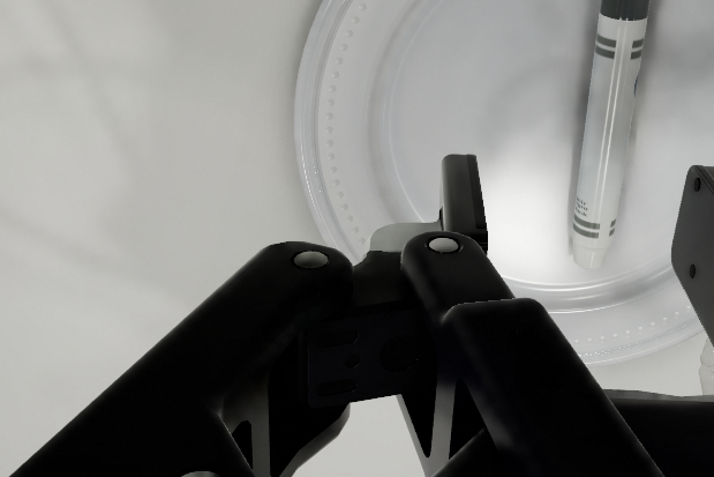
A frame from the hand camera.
<question>Determine the lateral and vertical displacement of the end effector required to align it with the spot at (594, 366) in the gripper frame.</question>
<answer>3.4 centimetres right, 12.5 centimetres down</answer>
<question>Am I, at my fingertips, closer than 7.4 centimetres to the spot at (551, 43)?</question>
<answer>No</answer>
<question>how much further does the gripper need to advance to be level with the spot at (594, 366)</question>
<answer>Roughly 11.8 centimetres</answer>
